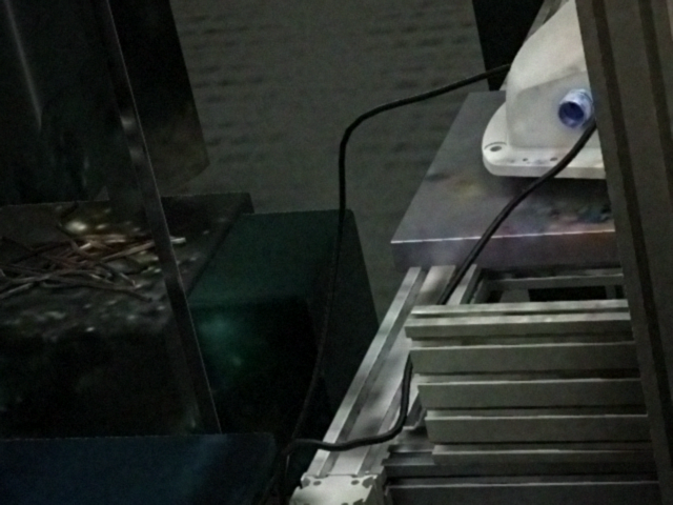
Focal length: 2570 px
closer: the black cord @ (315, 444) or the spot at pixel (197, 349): The black cord @ (315, 444).
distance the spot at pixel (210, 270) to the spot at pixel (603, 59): 1.60 m.
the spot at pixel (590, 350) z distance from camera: 1.54 m.
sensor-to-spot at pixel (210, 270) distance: 2.99 m.
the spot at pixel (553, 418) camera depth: 1.57 m.
